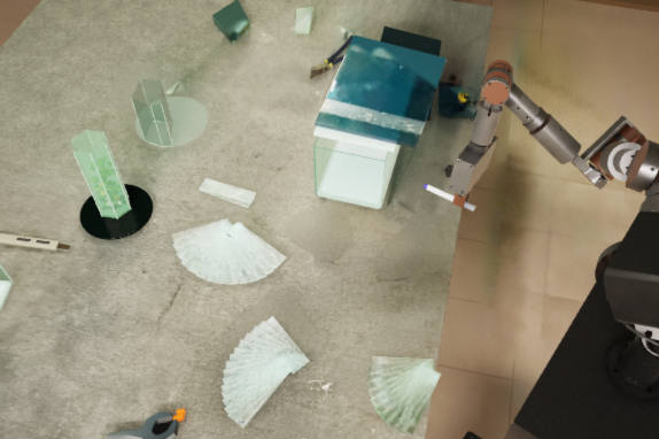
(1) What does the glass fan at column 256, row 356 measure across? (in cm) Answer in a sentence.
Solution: I'd put it at 20 cm.
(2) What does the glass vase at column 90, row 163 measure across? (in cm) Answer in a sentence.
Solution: I'd put it at 8 cm.
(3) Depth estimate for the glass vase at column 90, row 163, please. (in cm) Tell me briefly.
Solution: 150 cm from the camera.
